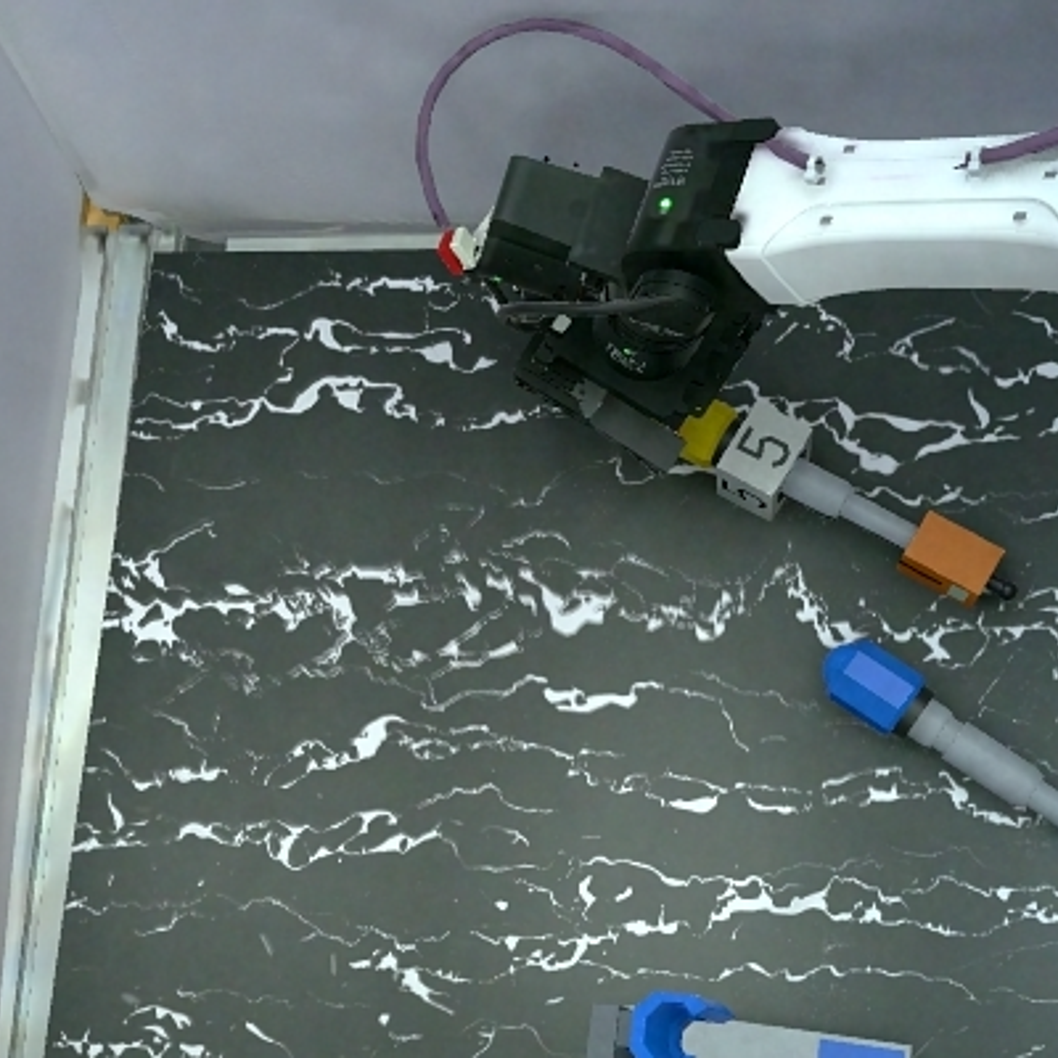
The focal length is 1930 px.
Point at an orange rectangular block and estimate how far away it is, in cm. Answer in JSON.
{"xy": [958, 569], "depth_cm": 106.4}
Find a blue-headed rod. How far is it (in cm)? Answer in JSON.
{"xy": [903, 704], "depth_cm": 104.1}
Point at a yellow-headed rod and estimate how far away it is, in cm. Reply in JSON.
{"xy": [837, 498], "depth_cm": 109.0}
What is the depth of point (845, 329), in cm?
115.8
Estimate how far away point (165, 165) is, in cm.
123.3
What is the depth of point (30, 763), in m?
1.19
